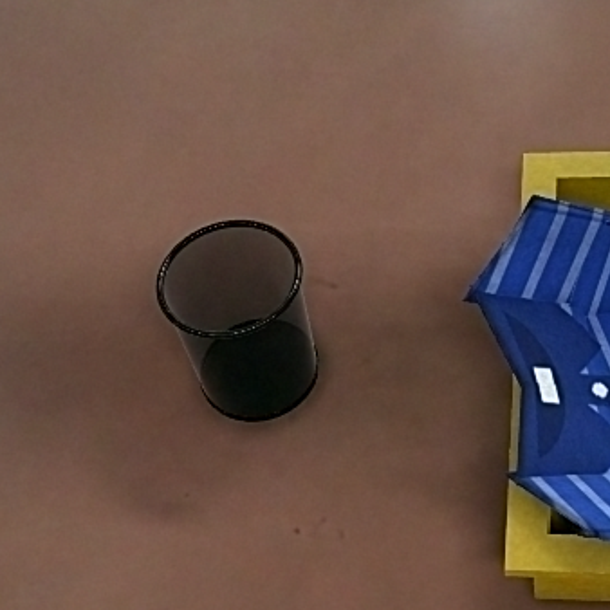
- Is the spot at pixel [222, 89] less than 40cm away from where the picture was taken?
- nope
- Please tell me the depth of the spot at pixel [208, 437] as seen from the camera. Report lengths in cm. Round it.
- 86cm
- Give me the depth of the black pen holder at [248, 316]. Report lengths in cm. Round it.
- 90cm
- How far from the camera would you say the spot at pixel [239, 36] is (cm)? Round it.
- 108cm
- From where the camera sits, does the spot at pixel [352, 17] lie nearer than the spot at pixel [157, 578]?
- nope
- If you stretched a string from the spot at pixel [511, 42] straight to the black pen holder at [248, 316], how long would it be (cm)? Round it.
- 32cm
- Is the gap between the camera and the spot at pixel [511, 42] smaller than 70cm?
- nope
